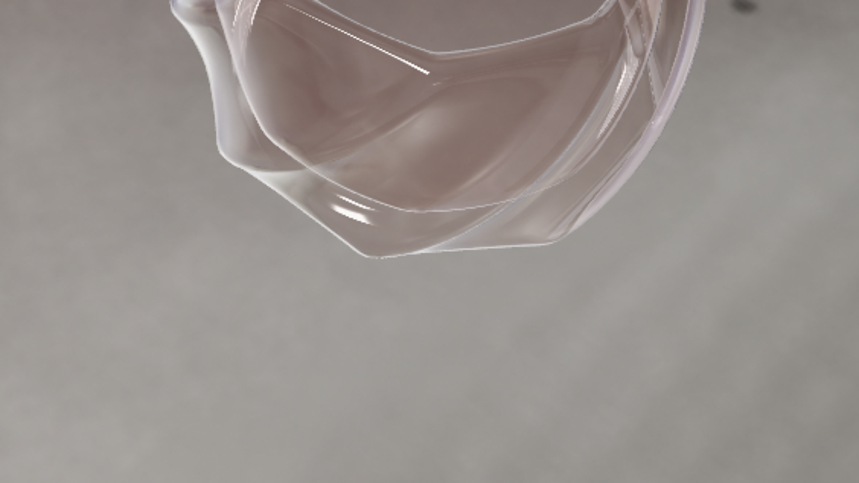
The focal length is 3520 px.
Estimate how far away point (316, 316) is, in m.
0.466
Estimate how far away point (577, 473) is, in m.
0.458
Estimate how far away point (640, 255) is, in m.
0.475
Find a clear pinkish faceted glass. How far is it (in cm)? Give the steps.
Location: (546, 26)
Endpoints: (185, 28), (702, 28)
Size in the image = 702 - 185 = 517 px
Real size ~ 6.6 cm
Distance = focal length * real size / size in the image = 3520 * 6.6 / 517 = 44.9 cm
